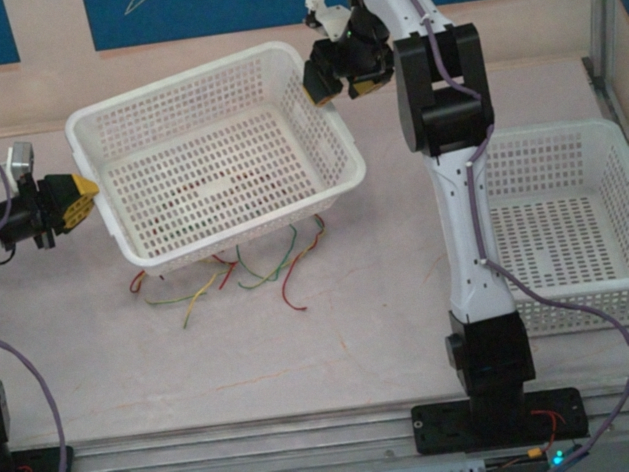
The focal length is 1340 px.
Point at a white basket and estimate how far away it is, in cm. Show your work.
Position in the image: (86, 127)
Endpoints: (94, 202), (334, 107)
Size in the image = sqrt((334 - 94)**2 + (202 - 107)**2) = 258 px
Physical size ~ 35.5 cm
Depth = focal length * physical size / size in the image = 1340 * 35.5 / 258 = 184.4 cm
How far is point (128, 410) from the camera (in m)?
1.689
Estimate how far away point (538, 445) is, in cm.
156.0
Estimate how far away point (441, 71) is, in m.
1.415
